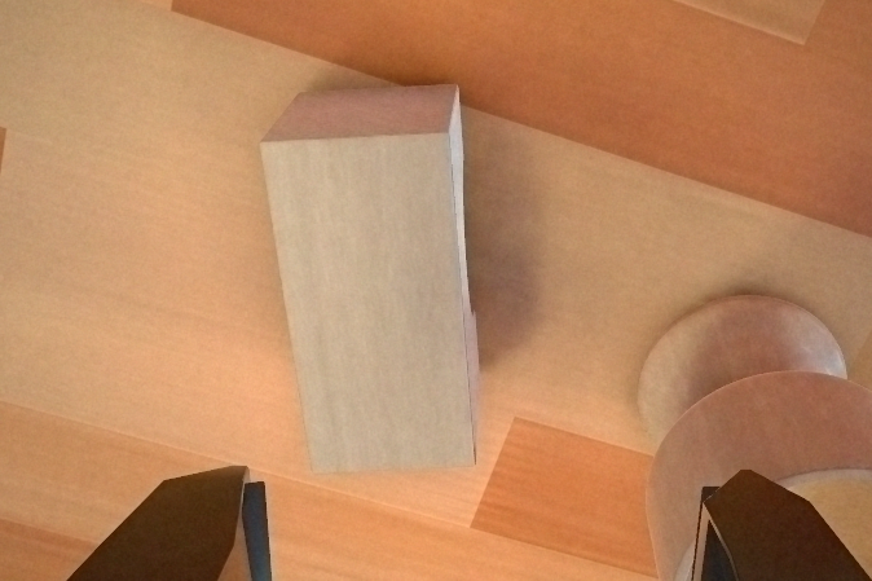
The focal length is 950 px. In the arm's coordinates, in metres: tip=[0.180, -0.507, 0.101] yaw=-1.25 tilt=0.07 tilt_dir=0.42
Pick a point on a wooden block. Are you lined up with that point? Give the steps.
Wooden block: pixel (371, 208)
Where the gripper would land: (487, 248)
Error right in the picture ≈ -0.017 m
Error up in the picture ≈ 0.021 m
Picture right, in the arm's axes = (cos(yaw), sin(yaw)) = (cos(-1.25), sin(-1.25)) = (0.315, -0.949)
Picture up, in the arm's axes = (-sin(yaw), cos(yaw)) = (0.949, 0.315)
Move = error right · picture right + error up · picture up = -0.017 · (0.315, -0.949) + 0.021 · (0.949, 0.315) = (0.015, 0.023) m
New position = tip + move = (0.180, -0.507) + (0.015, 0.023) = (0.195, -0.484) m
Distance to move = √(0.015² + 0.023²) = 0.027 m
Lined up (within 0.02 m)? 0.027 ≥ 0.02, so no
